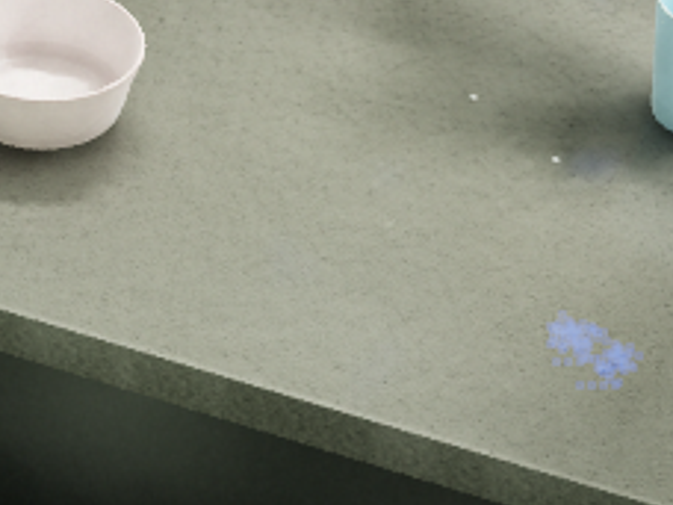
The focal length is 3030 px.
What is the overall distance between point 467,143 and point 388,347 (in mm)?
200

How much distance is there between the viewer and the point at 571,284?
5.643 ft

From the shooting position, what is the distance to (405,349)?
5.450 feet

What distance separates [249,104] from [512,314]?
0.234 metres

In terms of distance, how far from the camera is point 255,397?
1630 millimetres

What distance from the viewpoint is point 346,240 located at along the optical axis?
5.679 feet

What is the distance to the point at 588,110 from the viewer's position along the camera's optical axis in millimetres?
1855

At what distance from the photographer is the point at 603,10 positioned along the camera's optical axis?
1.943 metres

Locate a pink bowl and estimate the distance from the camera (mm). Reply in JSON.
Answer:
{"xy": [1, 84], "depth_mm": 1809}

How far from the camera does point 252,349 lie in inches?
64.88

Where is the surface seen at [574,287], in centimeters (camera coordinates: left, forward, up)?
(-13.3, 171.8, -2.0)

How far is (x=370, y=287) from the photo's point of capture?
1700mm

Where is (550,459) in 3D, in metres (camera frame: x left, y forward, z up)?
(-0.112, 1.604, -0.108)
